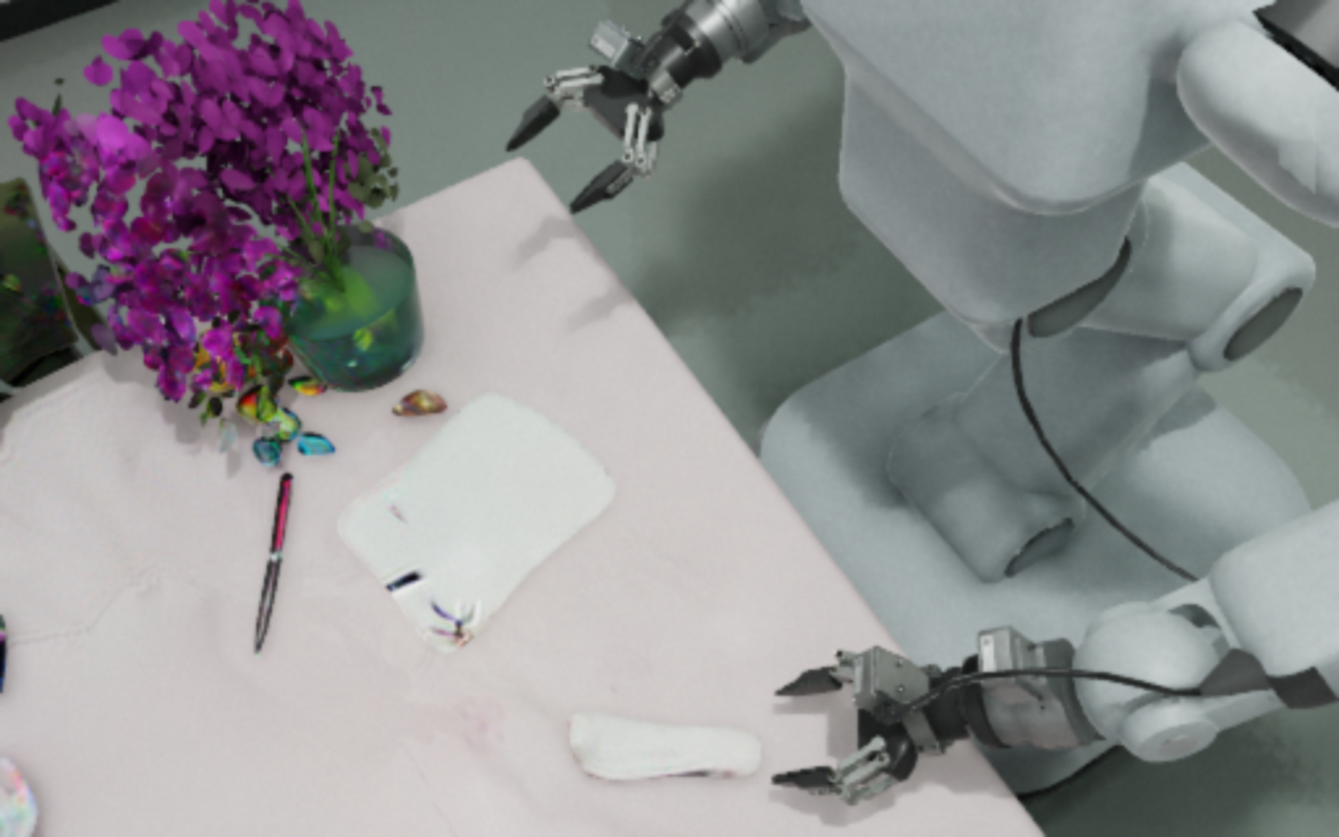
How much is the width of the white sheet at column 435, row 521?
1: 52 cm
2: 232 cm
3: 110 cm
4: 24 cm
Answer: 4
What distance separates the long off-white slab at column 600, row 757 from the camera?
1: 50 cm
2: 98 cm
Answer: 2
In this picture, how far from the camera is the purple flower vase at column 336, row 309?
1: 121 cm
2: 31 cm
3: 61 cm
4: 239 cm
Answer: 1
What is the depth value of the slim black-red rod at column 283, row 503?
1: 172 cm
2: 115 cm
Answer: 2
